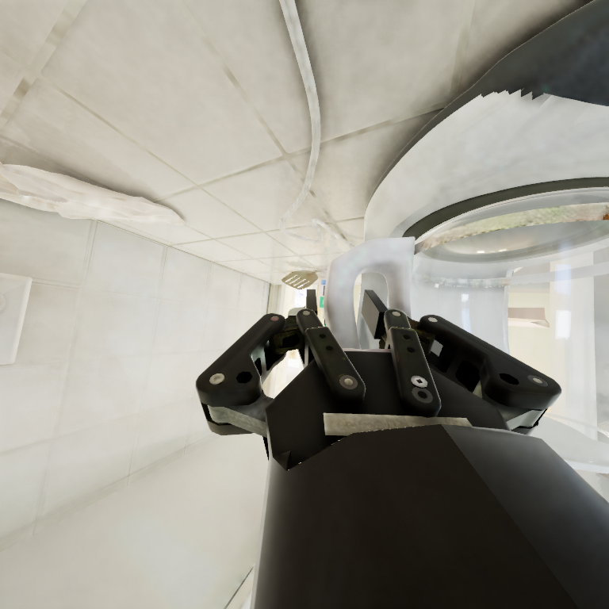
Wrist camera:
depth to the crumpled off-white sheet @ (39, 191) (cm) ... 20.9
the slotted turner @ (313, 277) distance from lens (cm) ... 54.6
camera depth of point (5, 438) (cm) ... 27.2
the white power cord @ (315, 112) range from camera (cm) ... 12.5
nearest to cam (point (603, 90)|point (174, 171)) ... point (603, 90)
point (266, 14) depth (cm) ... 9.4
